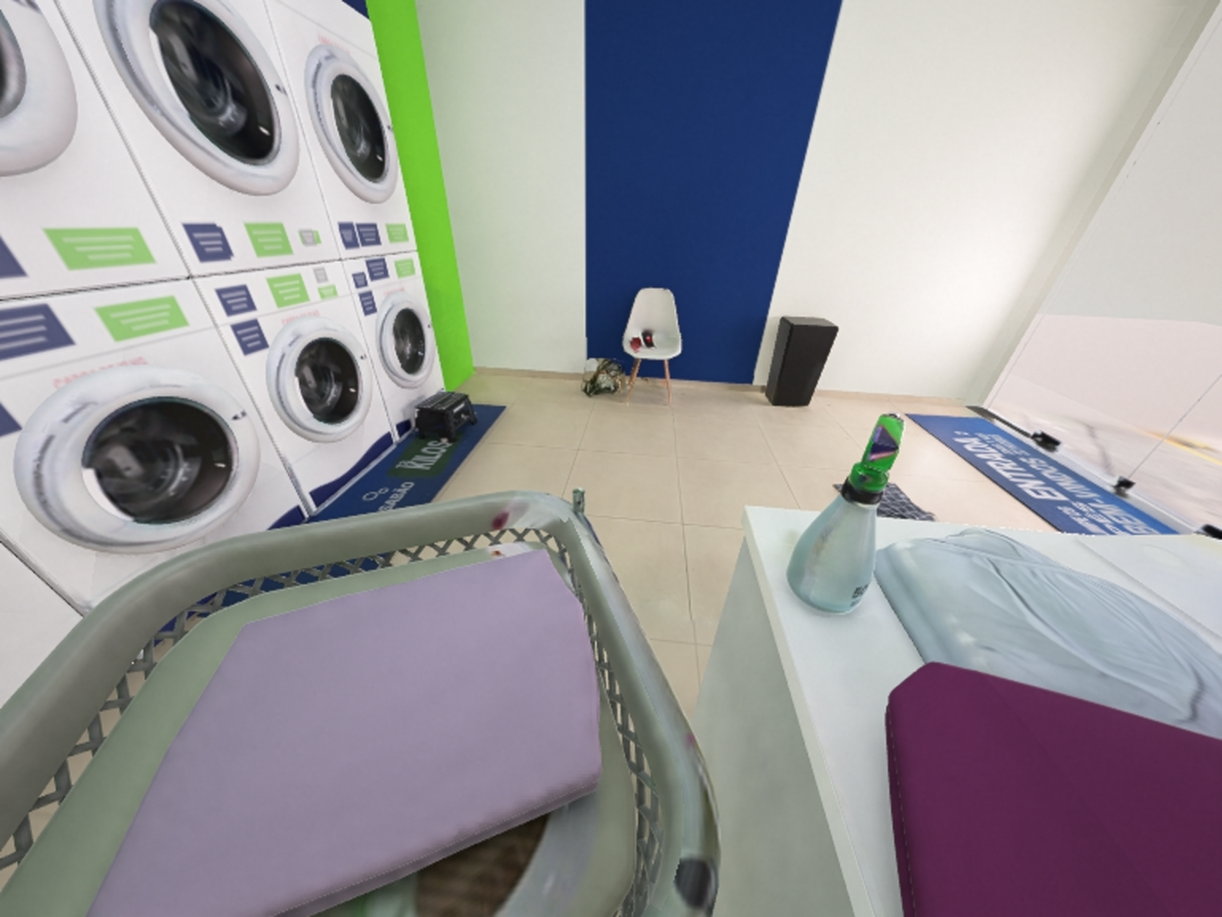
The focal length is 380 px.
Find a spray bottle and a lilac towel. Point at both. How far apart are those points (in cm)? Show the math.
Spray bottle: at (825, 586), depth ≈ 41.8 cm
Lilac towel: at (249, 811), depth ≈ 30.8 cm
Offset in the image plane ≈ 54.3 cm
Depth offset = 41.8 − 30.8 = 11.0 cm
Distance = √(offset in the image plane² + depth offset²) = √(54.3² + 11.0²) = 55.4 cm
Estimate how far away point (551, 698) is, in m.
0.385
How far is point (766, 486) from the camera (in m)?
2.070
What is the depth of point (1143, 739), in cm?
26.1
